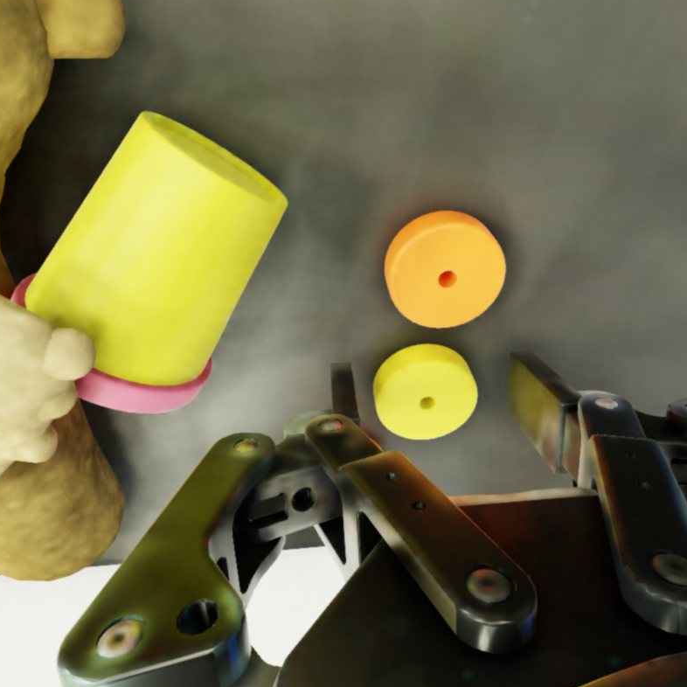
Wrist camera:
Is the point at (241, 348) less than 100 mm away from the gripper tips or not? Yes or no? Yes
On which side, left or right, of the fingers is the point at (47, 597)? Left
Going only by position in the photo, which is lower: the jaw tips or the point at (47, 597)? The point at (47, 597)
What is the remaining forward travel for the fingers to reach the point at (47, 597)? 13 mm
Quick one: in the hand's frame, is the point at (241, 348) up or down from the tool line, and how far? Up 11 mm
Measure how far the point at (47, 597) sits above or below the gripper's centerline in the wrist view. Down 91 mm
